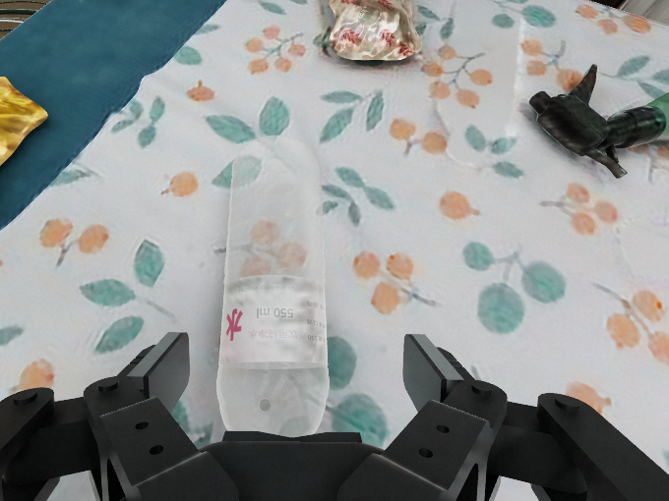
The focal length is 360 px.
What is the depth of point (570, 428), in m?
0.081
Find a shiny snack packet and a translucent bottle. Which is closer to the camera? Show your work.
Shiny snack packet: at (361, 22), depth ≈ 32.4 cm
Translucent bottle: at (286, 398), depth ≈ 16.9 cm
Comparison: 16.9 < 32.4
Closer to the camera: translucent bottle
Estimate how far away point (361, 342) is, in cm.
23.9
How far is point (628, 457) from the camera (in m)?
0.072
